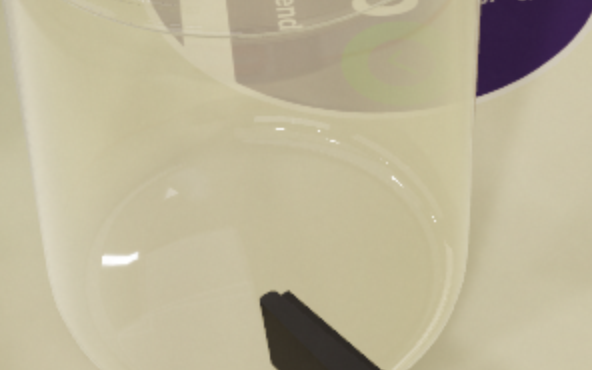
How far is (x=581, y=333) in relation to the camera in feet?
1.582

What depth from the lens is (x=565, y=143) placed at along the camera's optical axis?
522mm

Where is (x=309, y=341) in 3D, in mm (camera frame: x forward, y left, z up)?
(375, -2, -27)

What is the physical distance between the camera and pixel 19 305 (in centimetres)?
49.2

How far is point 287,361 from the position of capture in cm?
38.6

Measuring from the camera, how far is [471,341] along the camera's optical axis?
1.579 feet

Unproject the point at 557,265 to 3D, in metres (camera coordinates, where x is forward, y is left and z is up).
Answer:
(0.496, -0.060, -0.018)

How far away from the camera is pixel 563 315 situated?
1.594 feet

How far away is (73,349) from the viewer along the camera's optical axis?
0.483 metres

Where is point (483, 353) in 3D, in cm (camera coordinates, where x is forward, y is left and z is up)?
(47.9, -4.1, -3.7)

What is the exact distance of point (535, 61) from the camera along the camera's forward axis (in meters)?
0.541

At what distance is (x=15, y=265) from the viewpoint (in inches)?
19.68
